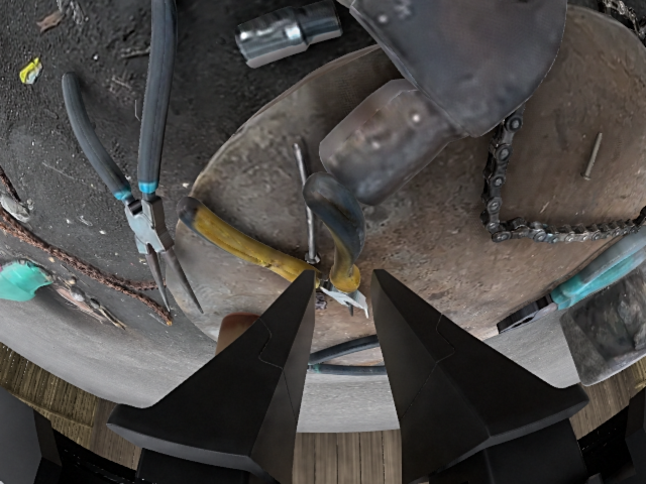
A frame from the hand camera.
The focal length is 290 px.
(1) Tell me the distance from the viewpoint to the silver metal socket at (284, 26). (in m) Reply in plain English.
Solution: From the lens, the silver metal socket at (284, 26) is about 0.085 m away.
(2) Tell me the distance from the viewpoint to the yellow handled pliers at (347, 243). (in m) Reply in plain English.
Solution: From the lens, the yellow handled pliers at (347, 243) is about 0.086 m away.
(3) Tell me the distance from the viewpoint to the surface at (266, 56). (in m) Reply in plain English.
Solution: From the lens, the surface at (266, 56) is about 0.095 m away.
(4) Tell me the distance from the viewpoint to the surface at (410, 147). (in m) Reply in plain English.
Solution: From the lens, the surface at (410, 147) is about 0.069 m away.
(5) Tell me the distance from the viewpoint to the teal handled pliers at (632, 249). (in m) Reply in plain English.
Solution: From the lens, the teal handled pliers at (632, 249) is about 0.123 m away.
